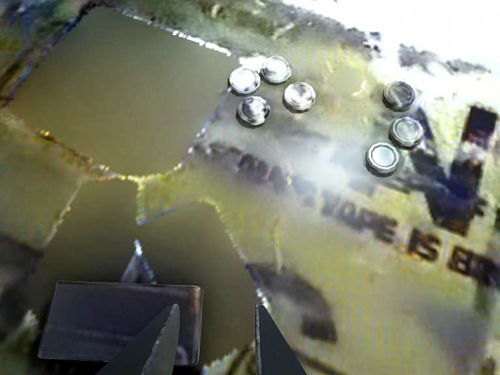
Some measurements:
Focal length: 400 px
side shift to align with the small round disc at (x=383, y=163): Right 1.9 inches
the spot at pixel (x=260, y=120) lateral displacement relative to the gripper: Right 0.4 inches
range to the spot at pixel (x=71, y=303) from gripper tips: 1.7 inches
fingertips to the small round disc at (x=383, y=163) along approach axis: 1.9 inches
sideways offset of the spot at pixel (x=164, y=300) from fingertips: Left 0.6 inches
the spot at pixel (x=164, y=300) camera range: 4.0 inches
